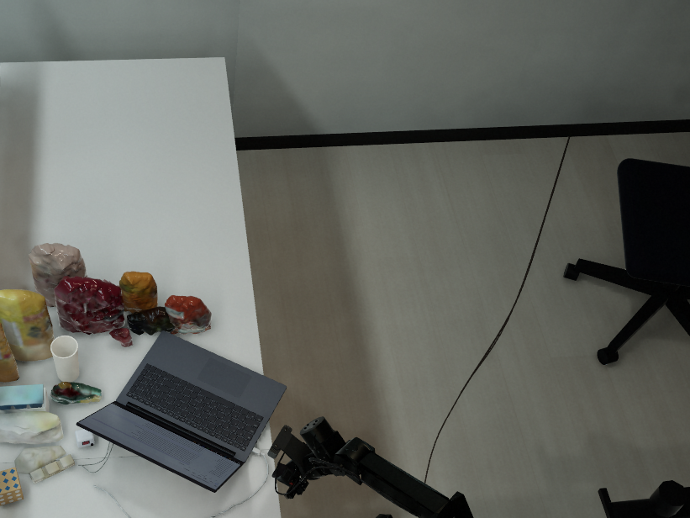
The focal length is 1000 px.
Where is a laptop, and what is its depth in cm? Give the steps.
Position in the image: (172, 428)
Edge pixels: (129, 380), (256, 442)
Apparent span = √((256 - 129)² + (442 - 380)²) = 141 px
Physical span ≈ 34.8 cm
Depth = focal length · physical span / apparent span = 1000 · 34.8 / 141 = 246.8 cm
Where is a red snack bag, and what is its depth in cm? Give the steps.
Position in the image: (85, 301)
Edge pixels: (56, 306), (123, 302)
Apparent span = √((123 - 56)² + (306 - 302)²) = 67 px
Physical span ≈ 16.6 cm
Depth = focal length · physical span / apparent span = 1000 · 16.6 / 67 = 247.8 cm
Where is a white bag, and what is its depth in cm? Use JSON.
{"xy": [28, 428], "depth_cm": 230.1}
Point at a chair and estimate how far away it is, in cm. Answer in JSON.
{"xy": [666, 224], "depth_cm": 314.7}
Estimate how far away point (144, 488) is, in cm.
228.8
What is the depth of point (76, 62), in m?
3.141
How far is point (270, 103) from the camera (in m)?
3.804
